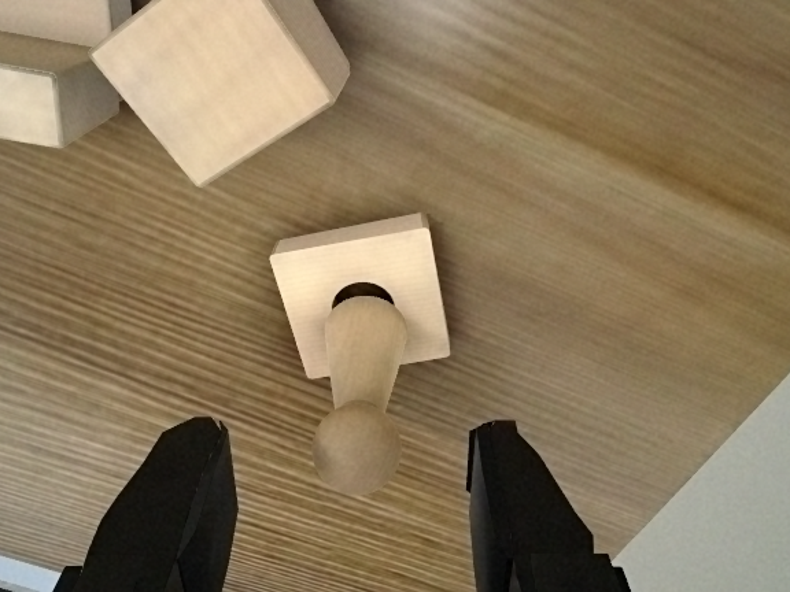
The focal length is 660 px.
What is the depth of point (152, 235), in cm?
19.1
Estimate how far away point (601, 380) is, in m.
0.213
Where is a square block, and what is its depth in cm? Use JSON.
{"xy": [303, 295], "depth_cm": 18.8}
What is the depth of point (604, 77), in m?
0.167
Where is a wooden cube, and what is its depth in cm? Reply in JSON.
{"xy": [178, 50], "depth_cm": 10.9}
